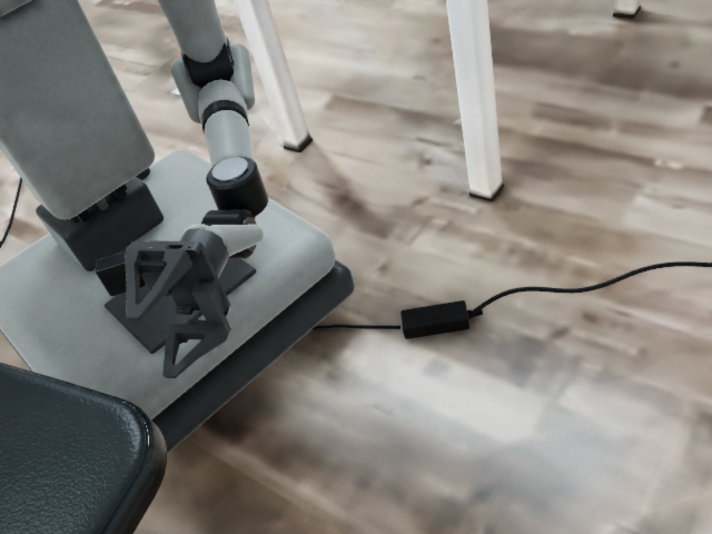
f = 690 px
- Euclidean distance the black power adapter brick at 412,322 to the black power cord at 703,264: 47.8 centimetres
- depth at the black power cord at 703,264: 111.9 centimetres
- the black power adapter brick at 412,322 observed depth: 117.0 centimetres
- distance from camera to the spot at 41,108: 86.5 centimetres
